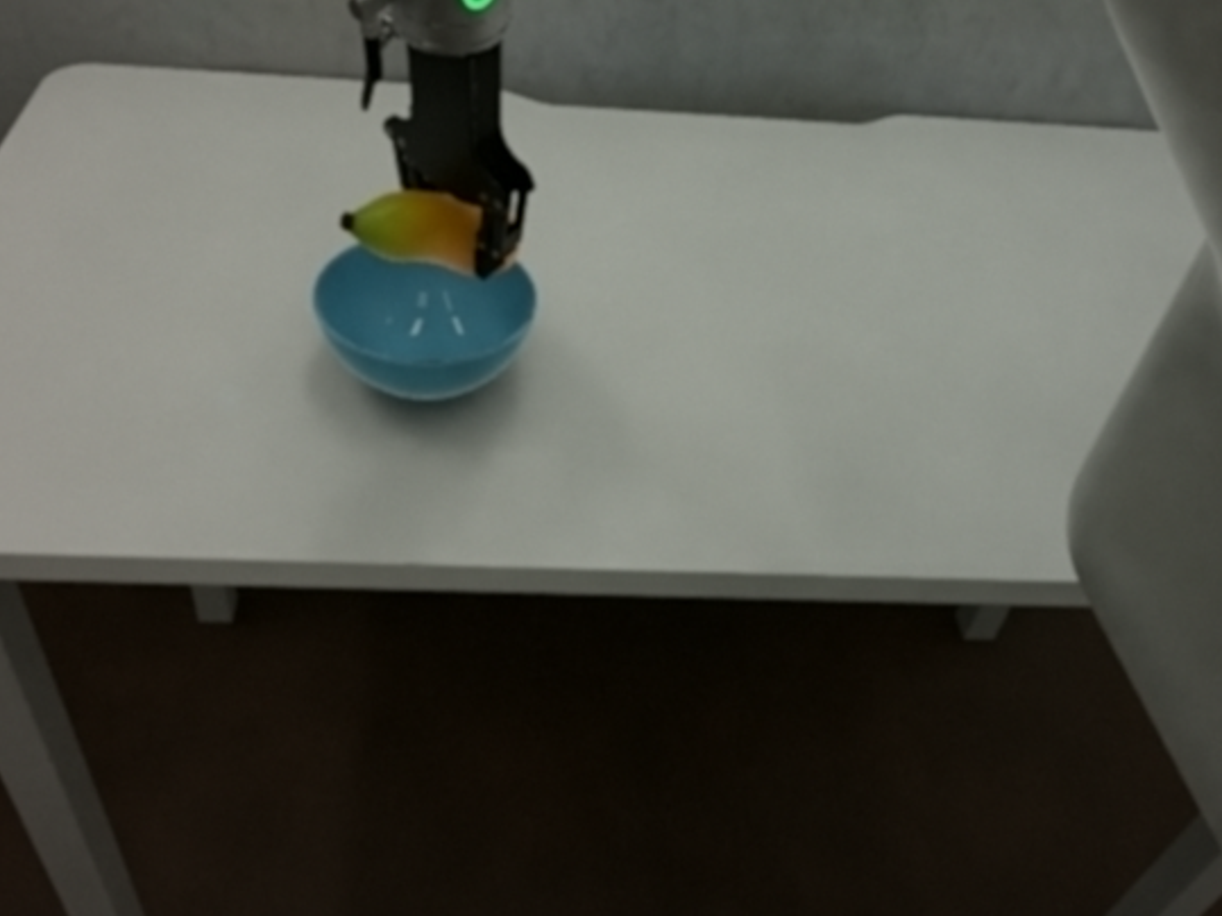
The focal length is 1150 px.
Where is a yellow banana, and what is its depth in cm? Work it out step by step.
Position in the image: (447, 232)
Opposite edges: (405, 260), (418, 190)
Size in pixels = sqrt((418 - 405)^2 + (260 - 190)^2) = 71 px
Real size ≈ 3.7 cm
Depth = focal length * real size / size in pixels = 1150 * 3.7 / 71 = 59.9 cm
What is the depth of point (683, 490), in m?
0.737
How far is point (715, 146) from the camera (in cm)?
106.8
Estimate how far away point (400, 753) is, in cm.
141.9
